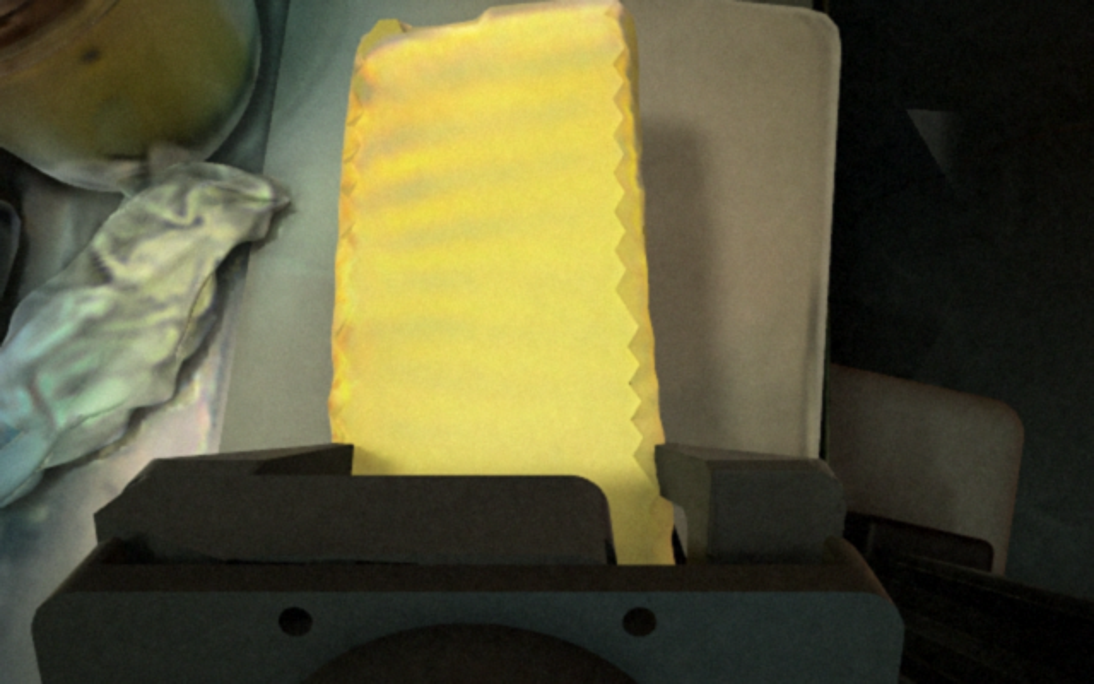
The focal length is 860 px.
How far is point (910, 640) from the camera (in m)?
0.716
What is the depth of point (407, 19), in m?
0.310
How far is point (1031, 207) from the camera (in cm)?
116.4
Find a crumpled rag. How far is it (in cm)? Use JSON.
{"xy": [96, 339], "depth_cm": 27.8}
